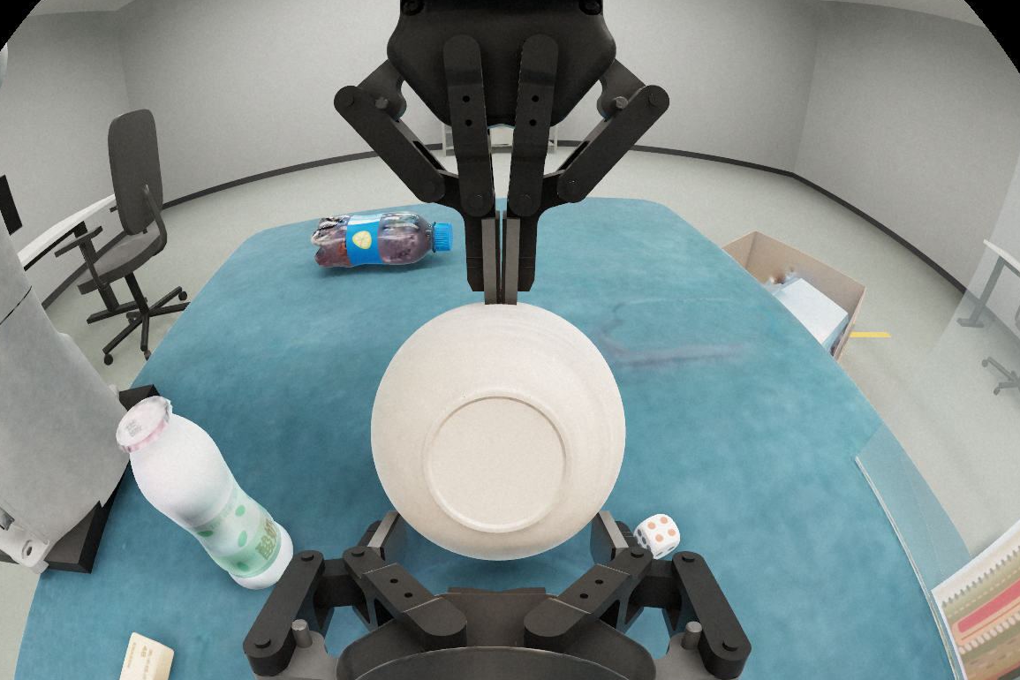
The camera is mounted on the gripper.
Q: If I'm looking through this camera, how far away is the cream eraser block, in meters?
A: 0.122
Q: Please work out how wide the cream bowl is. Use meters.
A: 0.095
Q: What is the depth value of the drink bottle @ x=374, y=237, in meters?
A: 0.387
